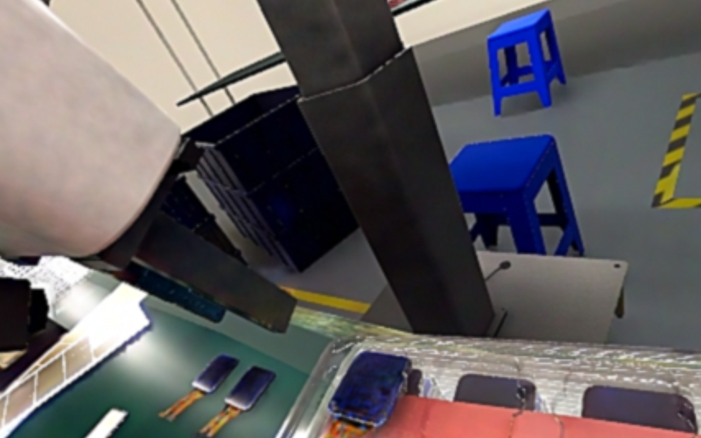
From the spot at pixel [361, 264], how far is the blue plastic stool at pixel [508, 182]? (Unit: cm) 93.0
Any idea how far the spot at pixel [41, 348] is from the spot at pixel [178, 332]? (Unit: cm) 25.3
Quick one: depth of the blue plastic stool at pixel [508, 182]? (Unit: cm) 97.2
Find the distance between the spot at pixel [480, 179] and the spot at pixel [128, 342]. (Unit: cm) 87.9
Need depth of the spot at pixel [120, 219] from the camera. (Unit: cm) 9.4
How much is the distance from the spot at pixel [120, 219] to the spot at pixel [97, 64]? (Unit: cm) 3.4
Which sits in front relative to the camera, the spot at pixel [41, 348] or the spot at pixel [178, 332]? spot at pixel [178, 332]
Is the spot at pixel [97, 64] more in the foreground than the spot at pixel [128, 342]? Yes.
